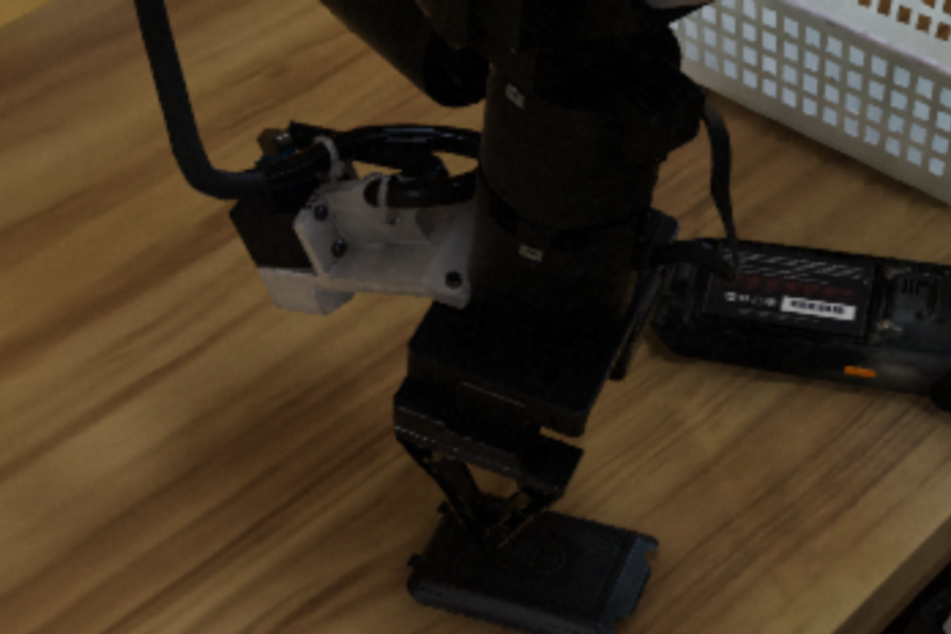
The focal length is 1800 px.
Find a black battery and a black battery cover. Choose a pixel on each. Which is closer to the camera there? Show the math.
Black battery: at (758, 291), depth ≈ 80.3 cm
Black battery cover: at (547, 586), depth ≈ 69.6 cm
Depths: 69.6 < 80.3
Closer: black battery cover
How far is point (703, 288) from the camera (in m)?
0.812
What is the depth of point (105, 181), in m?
0.892
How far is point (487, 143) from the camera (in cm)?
55.3
